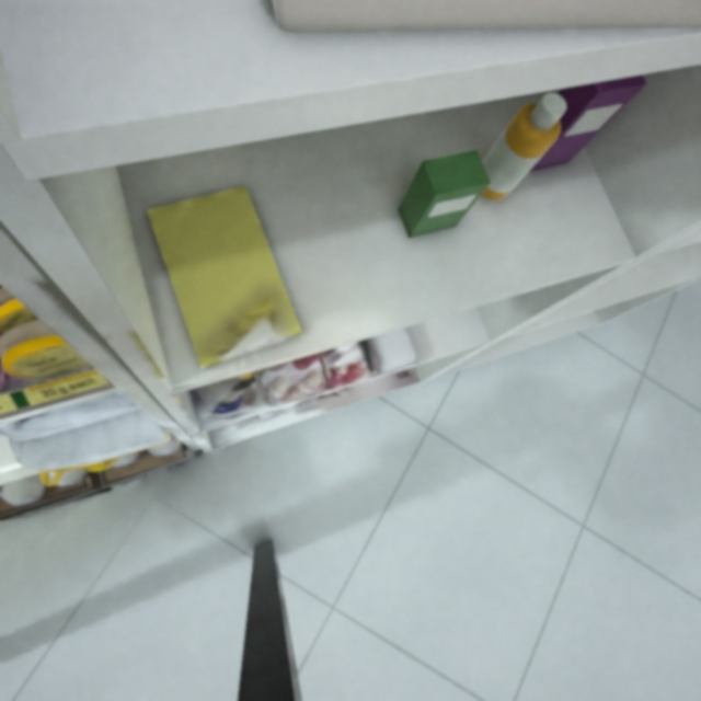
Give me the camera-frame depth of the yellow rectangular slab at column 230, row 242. 520 millimetres.
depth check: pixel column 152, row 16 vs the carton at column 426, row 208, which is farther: The carton at column 426, row 208.
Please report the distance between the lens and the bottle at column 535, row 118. 491 millimetres.
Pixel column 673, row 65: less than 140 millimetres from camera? No.
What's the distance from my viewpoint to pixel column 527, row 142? 503 millimetres.
